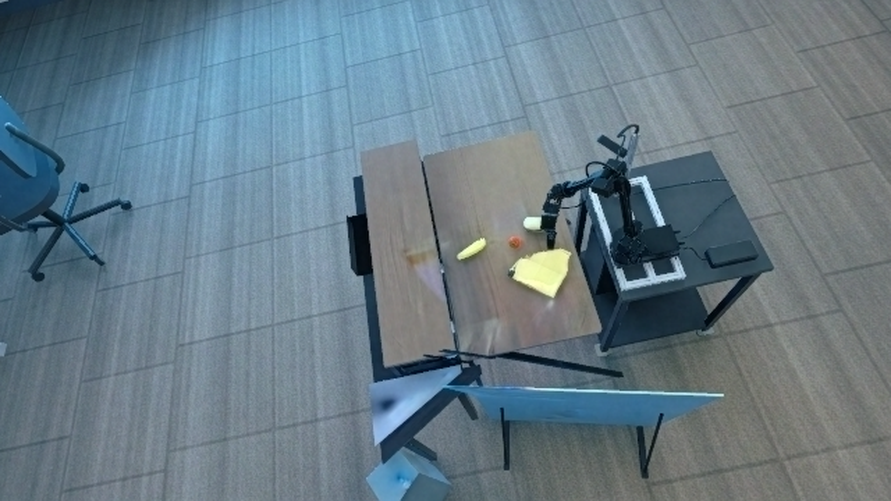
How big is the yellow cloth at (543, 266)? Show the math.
Real span ≈ 14.0 cm
Edges: (524, 257), (565, 277)
Apparent span = sqrt((565 - 524)^2 + (277 - 257)^2) = 46 px
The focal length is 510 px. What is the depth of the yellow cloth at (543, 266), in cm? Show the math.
Depth = focal length * real span / apparent span = 510 * 14.0 / 46 = 155.2 cm
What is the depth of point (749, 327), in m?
2.172
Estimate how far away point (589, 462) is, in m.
2.028
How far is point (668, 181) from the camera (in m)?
1.752
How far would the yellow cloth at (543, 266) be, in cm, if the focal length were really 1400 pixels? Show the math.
Depth = focal length * real span / apparent span = 1400 * 14.0 / 46 = 426.1 cm
